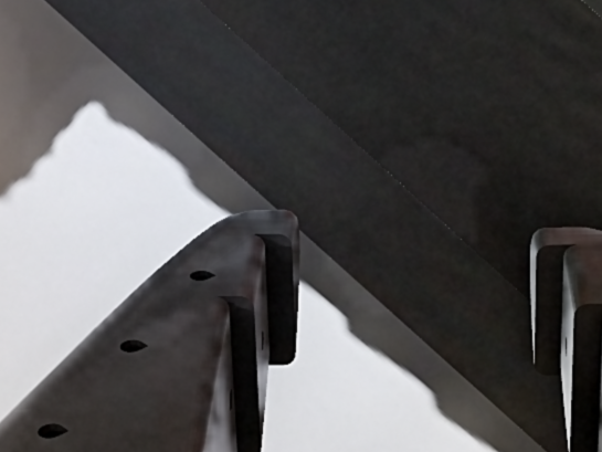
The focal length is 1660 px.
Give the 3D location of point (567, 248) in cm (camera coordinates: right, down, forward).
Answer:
(1.9, 0.2, 12.0)

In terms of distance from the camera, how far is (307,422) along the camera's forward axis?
0.577 ft

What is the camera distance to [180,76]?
0.569 ft

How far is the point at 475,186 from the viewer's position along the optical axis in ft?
0.568

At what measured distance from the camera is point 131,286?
175mm

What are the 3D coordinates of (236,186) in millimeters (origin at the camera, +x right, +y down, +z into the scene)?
(-7, -4, 174)

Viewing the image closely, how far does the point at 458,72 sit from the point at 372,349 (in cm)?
3.0

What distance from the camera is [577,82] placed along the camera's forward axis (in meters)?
0.171

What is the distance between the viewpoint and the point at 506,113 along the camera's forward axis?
0.172m

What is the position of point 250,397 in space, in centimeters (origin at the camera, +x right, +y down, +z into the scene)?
(-0.4, 1.2, 11.8)

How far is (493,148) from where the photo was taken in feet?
0.566

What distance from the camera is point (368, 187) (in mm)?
174

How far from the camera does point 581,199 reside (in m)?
0.173
